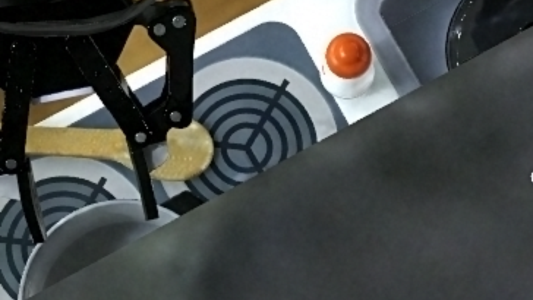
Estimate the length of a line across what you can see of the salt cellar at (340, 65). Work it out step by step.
Physical size ≈ 3.4 cm
Endpoints: (321, 65), (373, 65)
Size in the image = 373 − 321 = 52 px
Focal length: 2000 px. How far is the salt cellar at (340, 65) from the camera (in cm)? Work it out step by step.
Distance = focal length × physical size / size in the image = 2000 × 3.4 / 52 = 130.8 cm
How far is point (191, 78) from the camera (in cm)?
95.2
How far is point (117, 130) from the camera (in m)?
1.267
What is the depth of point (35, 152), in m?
1.265
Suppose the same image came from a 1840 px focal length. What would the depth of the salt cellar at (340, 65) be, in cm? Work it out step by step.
Distance = focal length × physical size / size in the image = 1840 × 3.4 / 52 = 120.3 cm
